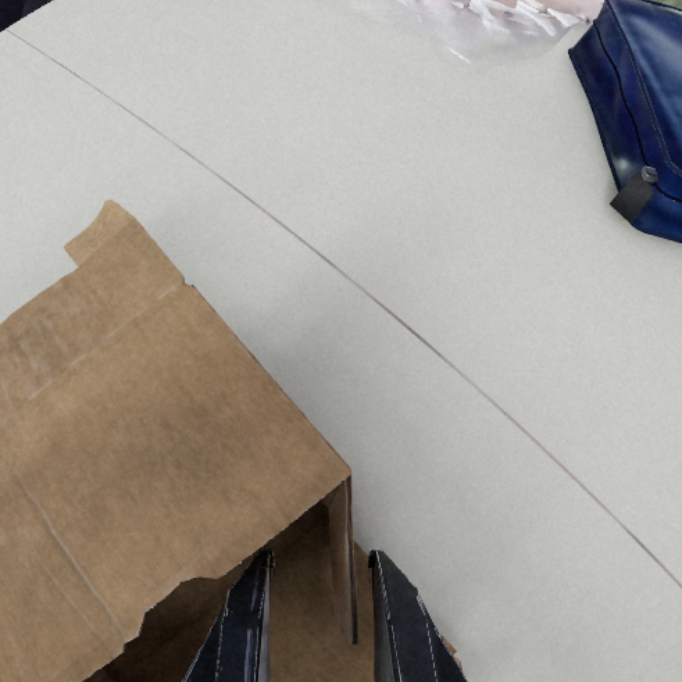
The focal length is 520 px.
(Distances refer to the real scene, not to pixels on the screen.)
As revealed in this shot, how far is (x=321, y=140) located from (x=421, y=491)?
6.76 inches

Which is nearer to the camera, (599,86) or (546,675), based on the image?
(546,675)

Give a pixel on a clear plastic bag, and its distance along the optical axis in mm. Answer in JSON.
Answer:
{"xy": [528, 3], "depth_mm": 316}

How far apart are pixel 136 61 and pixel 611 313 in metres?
0.30

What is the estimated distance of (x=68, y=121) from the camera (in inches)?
10.12

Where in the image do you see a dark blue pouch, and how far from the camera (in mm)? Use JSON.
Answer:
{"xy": [671, 99], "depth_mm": 217}

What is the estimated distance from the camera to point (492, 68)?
28.3cm

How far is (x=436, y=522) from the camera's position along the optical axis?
0.17 m

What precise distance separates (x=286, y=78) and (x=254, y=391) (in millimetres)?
221

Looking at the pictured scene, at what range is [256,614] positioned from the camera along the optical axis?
0.09m

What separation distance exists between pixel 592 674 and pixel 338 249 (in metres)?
0.20

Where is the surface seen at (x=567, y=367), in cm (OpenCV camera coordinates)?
(9.2, 0.9, 20.0)

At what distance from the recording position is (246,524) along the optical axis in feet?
0.35

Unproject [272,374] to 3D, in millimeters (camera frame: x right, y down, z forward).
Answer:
(-25, 12, 195)

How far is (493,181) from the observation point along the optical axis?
24.1 centimetres

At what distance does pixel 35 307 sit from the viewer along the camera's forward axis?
132 millimetres

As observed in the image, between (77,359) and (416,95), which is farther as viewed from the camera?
(416,95)

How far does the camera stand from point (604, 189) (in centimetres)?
24.5

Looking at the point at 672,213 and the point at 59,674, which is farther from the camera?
the point at 672,213
